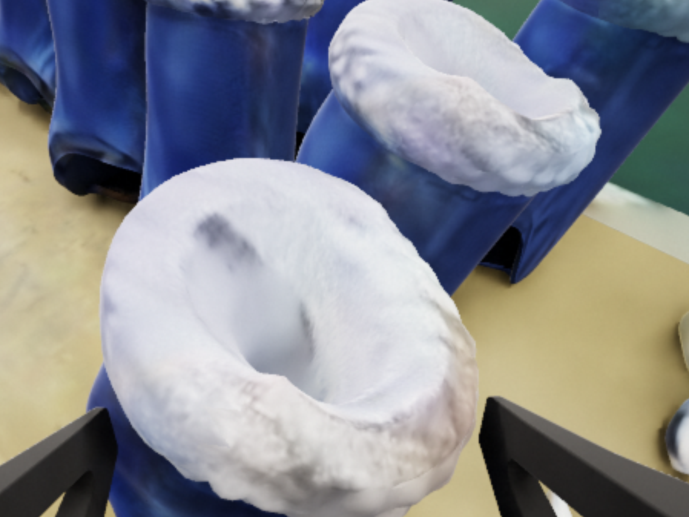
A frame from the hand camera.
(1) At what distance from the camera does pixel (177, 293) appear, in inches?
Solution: 3.5 in
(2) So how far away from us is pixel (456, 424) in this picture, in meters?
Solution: 0.100 m
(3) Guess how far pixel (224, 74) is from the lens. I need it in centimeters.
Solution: 21.9 cm
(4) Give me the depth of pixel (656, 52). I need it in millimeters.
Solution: 226 mm
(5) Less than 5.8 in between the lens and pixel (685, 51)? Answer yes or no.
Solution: no
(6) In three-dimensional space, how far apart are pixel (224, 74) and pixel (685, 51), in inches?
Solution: 7.4 in
